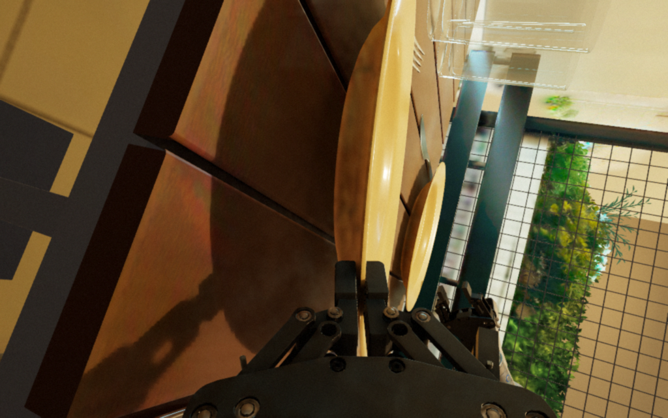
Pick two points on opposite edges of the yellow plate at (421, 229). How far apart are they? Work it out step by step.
Real size ≈ 17.0 cm
Opposite edges: (405, 297), (435, 171)
Size in pixels = √((435 − 405)² + (297 − 171)²) = 130 px
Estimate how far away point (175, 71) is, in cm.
12.7
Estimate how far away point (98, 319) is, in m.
0.11
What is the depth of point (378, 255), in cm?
29.4
